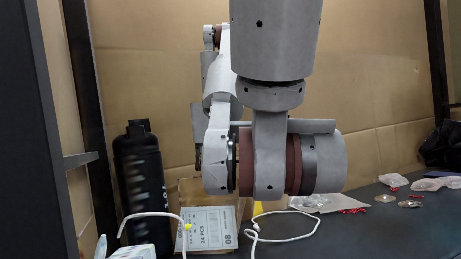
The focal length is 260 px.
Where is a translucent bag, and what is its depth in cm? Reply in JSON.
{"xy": [396, 182], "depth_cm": 80.4}
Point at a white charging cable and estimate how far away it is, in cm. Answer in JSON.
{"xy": [185, 229], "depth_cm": 39.1}
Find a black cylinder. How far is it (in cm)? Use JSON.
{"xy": [148, 196], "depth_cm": 50.9}
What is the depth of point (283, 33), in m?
0.17
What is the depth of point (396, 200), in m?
0.69
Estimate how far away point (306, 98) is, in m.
0.77
